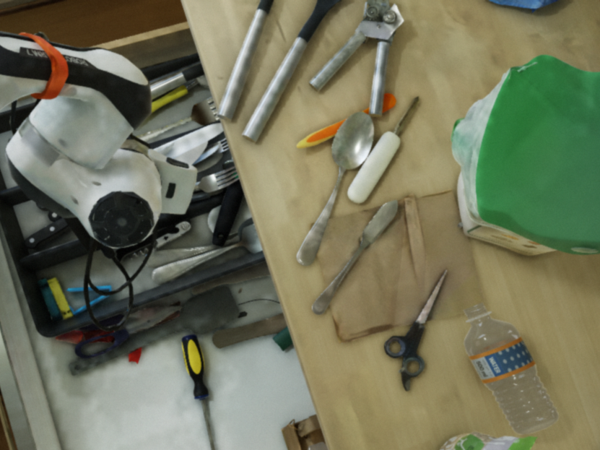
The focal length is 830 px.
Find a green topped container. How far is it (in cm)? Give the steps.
Position in the image: (569, 158)
Endpoints: (575, 67), (577, 254)
Span in the image = √((577 − 575)² + (254 − 67)²) = 187 px
Actual span ≈ 21.8 cm
Distance = focal length × actual span ÷ span in the image = 830 × 21.8 ÷ 187 = 96.8 cm
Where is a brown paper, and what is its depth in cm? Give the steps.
Position in the image: (388, 290)
Endpoints: (344, 276), (469, 245)
Span in the image = √((469 − 344)² + (276 − 245)²) = 129 px
Actual span ≈ 18.1 cm
Distance = focal length × actual span ÷ span in the image = 830 × 18.1 ÷ 129 = 116.5 cm
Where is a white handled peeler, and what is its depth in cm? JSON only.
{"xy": [383, 146], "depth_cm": 114.2}
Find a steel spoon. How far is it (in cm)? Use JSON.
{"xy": [359, 140], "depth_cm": 114.9}
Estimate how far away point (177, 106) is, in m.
1.32
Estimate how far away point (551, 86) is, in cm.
95.1
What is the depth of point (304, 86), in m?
1.16
